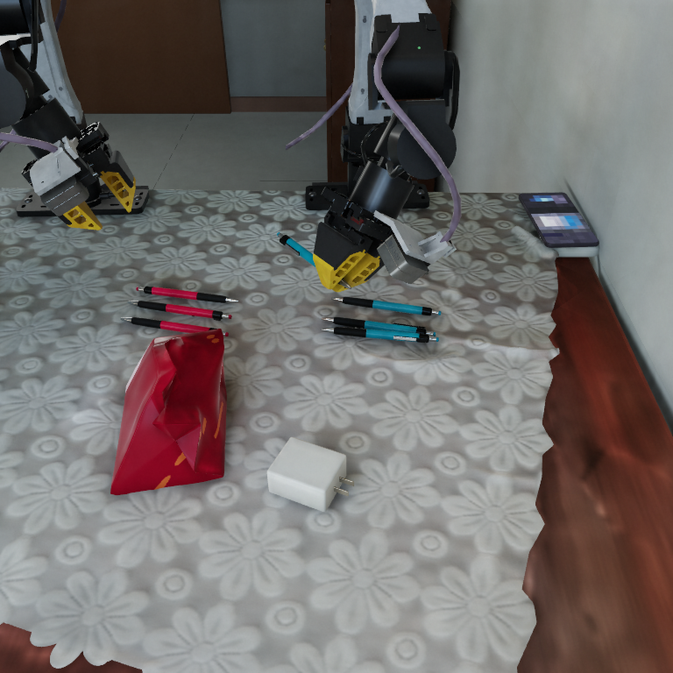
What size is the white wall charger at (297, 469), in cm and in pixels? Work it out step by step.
Real span ≈ 6.7 cm
Opposite edges: (273, 461), (340, 485)
Apparent span = sqrt((340 - 273)^2 + (485 - 461)^2) = 71 px
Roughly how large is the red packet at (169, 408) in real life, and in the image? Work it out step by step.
Real span ≈ 15.4 cm
Opposite edges: (167, 487), (172, 335)
Apparent span = sqrt((172 - 167)^2 + (487 - 335)^2) = 152 px
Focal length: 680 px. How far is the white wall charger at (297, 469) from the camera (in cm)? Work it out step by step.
Distance = focal length * real span / apparent span = 680 * 6.7 / 71 = 64.2 cm
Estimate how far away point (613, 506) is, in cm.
61.8
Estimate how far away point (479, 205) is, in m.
1.09
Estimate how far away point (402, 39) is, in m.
0.68
